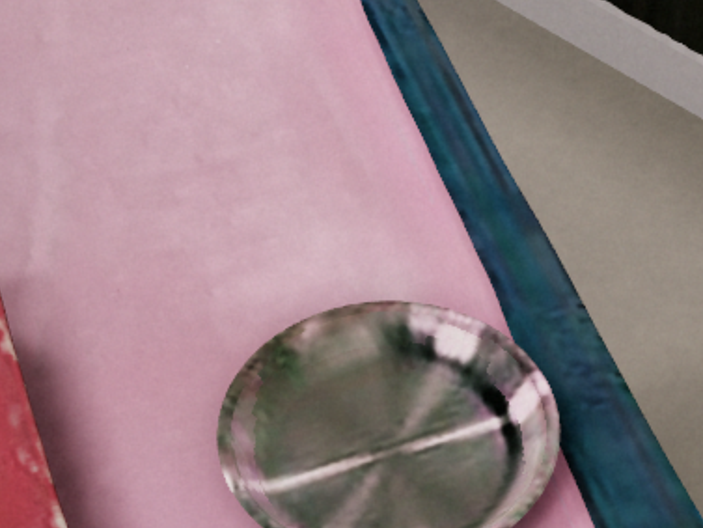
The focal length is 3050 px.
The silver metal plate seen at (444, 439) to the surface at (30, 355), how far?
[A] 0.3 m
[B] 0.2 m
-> B
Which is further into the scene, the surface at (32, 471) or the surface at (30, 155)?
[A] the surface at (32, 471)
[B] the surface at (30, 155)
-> B
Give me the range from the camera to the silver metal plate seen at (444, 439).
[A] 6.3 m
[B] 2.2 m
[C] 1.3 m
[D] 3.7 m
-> C
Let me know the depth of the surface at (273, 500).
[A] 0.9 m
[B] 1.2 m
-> B
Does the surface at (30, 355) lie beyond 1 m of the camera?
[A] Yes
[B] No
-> A
